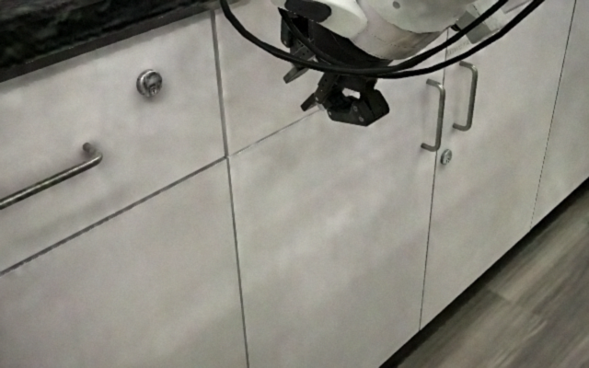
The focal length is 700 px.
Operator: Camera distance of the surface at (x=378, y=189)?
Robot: The camera sees the surface at (x=378, y=189) at a depth of 0.972 metres.
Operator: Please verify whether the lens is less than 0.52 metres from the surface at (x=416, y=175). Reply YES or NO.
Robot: NO
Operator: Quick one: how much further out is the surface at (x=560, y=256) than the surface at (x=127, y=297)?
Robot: The extra depth of the surface at (x=560, y=256) over the surface at (x=127, y=297) is 0.897 metres.
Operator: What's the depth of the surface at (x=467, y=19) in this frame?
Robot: The depth at the surface at (x=467, y=19) is 0.536 metres.
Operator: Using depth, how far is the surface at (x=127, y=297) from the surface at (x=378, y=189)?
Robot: The actual distance between the surface at (x=127, y=297) and the surface at (x=378, y=189) is close to 0.411 metres.
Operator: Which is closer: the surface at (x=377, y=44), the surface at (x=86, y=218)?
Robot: Between the surface at (x=377, y=44) and the surface at (x=86, y=218), the one more in the foreground is the surface at (x=377, y=44).
